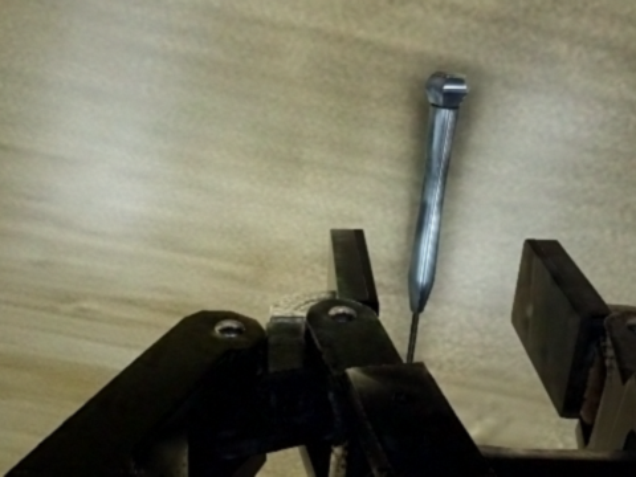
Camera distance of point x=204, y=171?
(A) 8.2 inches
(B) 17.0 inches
A
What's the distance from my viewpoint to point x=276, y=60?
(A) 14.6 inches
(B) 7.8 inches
B
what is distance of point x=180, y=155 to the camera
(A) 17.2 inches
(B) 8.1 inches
B
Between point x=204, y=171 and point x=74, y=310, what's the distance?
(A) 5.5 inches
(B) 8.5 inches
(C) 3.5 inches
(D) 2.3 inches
D
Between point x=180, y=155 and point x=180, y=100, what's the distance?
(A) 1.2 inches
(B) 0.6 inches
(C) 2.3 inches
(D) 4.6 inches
B
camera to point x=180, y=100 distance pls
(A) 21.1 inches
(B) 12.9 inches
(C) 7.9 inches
C
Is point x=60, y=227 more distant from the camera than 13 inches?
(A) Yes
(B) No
B
